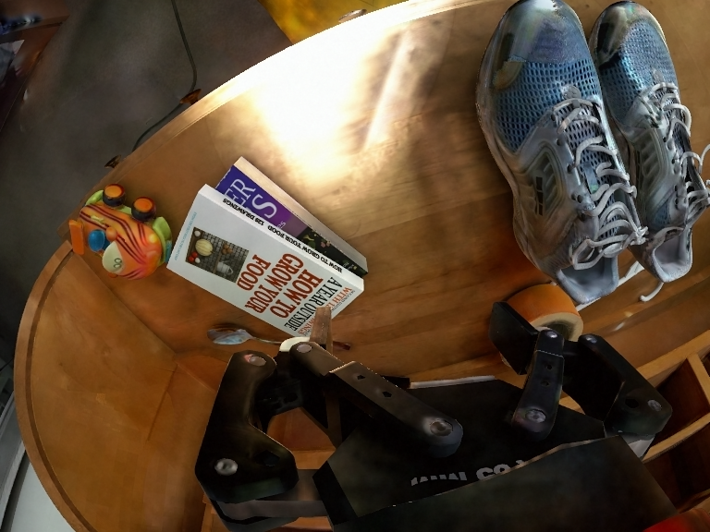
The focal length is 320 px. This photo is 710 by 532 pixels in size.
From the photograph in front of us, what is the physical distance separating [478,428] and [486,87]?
21.7cm

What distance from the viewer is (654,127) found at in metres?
0.15

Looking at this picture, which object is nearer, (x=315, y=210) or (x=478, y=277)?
(x=315, y=210)

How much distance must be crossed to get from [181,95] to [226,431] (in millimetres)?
1126

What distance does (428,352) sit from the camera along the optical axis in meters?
0.45

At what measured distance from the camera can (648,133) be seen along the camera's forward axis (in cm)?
15.9

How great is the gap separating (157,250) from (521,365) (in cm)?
33.8

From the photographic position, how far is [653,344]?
34.5 cm

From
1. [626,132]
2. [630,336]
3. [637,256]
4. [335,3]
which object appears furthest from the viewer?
[630,336]

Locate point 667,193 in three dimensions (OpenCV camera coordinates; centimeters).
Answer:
(24.5, -5.7, 16.1)

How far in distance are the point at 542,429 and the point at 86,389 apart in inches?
19.41

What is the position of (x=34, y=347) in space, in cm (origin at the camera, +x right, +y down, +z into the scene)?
(-40.1, 10.2, 24.6)

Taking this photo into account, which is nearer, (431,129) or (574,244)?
(574,244)

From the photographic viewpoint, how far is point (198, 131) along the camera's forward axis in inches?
9.86

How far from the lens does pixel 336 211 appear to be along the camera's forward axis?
11.96 inches

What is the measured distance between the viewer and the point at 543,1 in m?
0.12

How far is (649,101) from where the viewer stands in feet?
0.48
